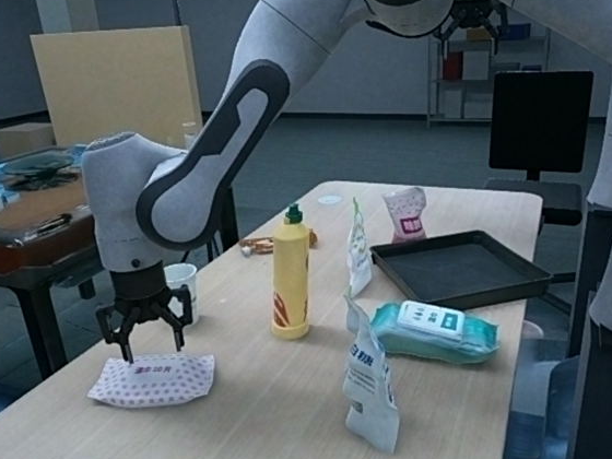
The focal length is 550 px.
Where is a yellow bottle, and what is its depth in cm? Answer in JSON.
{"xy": [287, 274], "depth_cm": 91.5}
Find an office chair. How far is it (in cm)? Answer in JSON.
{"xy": [566, 206], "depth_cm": 226.4}
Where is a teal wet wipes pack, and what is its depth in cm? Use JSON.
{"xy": [439, 339], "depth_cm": 85.7}
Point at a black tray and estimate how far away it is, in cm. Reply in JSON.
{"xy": [411, 267], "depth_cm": 119.1}
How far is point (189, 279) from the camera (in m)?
0.984
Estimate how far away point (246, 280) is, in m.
1.186
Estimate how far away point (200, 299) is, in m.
1.112
